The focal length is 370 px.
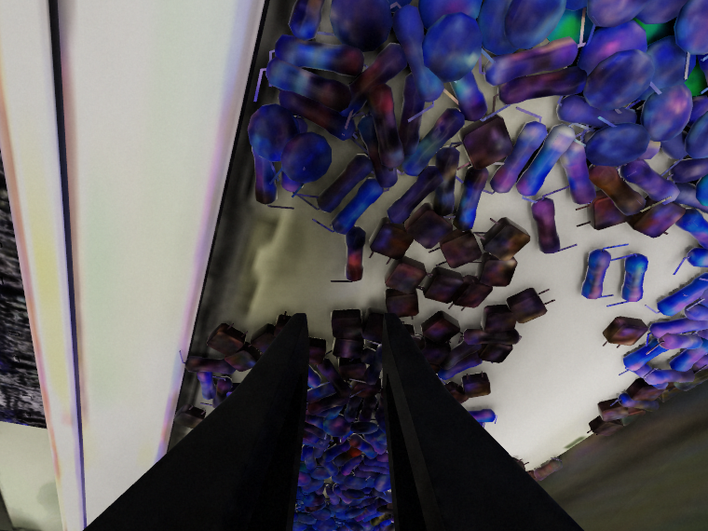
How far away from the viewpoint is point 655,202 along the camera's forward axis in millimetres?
95

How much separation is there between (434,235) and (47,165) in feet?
0.317

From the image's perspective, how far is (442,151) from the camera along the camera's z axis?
0.284 feet

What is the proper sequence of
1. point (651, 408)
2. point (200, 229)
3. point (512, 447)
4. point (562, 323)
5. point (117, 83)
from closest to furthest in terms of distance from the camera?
point (117, 83) → point (200, 229) → point (562, 323) → point (651, 408) → point (512, 447)

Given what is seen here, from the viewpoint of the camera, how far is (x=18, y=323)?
13.6cm

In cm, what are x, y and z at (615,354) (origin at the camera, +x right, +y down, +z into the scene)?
(9.7, 3.3, 13.9)

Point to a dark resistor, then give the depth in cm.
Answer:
(356, 252), 10.2 cm

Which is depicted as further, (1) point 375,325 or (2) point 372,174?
(1) point 375,325

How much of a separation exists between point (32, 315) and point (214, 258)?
0.216ft

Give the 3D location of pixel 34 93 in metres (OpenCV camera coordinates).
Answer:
(-0.068, -0.037, 0.080)

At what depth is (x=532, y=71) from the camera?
76 millimetres

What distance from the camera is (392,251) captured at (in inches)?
4.06

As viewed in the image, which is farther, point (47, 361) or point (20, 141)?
point (47, 361)

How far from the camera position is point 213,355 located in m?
0.136

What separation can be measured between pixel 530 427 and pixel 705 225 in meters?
0.111

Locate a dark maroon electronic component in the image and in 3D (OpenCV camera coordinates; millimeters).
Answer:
(414, 272), at (17, 2, 108)

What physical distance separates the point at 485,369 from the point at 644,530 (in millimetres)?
87

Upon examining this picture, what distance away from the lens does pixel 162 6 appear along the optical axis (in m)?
0.071

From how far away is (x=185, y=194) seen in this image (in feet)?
0.310
